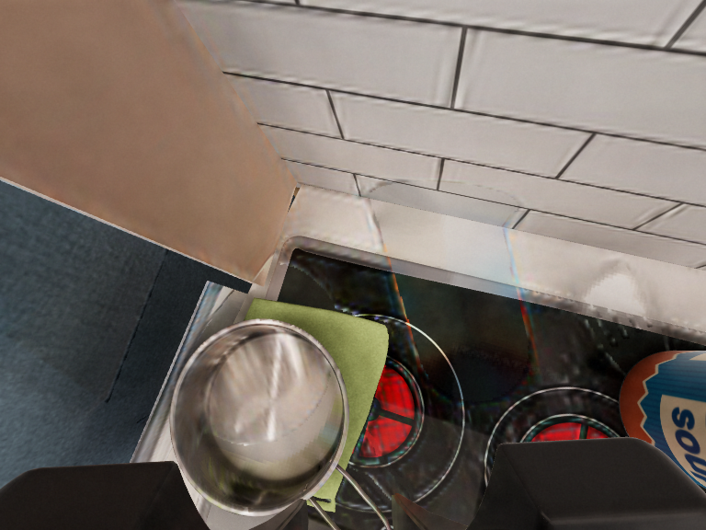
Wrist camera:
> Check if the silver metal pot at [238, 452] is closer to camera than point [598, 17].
No.
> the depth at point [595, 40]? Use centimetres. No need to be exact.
Approx. 10 centimetres.
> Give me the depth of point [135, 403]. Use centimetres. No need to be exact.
Approx. 39 centimetres.
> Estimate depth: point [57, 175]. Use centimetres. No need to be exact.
Approx. 11 centimetres.
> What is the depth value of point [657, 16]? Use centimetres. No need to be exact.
Approx. 9 centimetres.
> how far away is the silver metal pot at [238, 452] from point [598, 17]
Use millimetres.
Approx. 254 millimetres.
